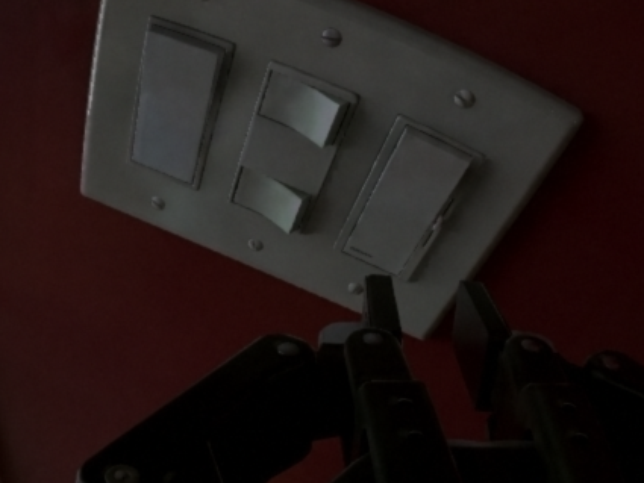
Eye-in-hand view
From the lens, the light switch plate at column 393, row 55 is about 0.182 meters away.
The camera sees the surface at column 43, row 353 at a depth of 0.358 meters.
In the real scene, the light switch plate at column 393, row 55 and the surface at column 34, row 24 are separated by 0.145 meters, point to point.
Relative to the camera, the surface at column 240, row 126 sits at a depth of 0.212 meters.
